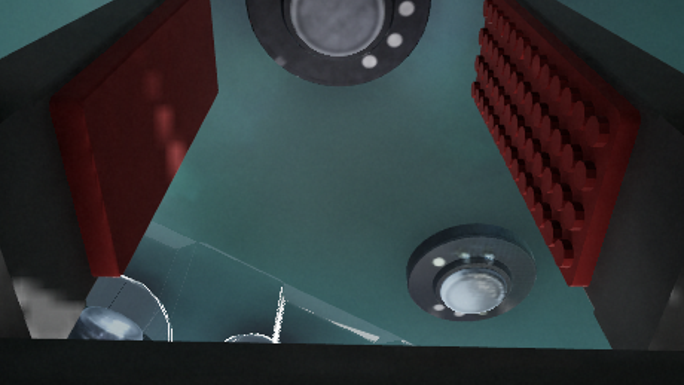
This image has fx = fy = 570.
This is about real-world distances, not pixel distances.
I'm wondering how far the spot at pixel (559, 379) is from the spot at pixel (644, 201).
0.033 m
how far apart the spot at pixel (668, 312) and the spot at pixel (513, 357)
0.030 m
I'm checking: the spot at pixel (644, 201) further than 0.023 m from the camera?
Yes
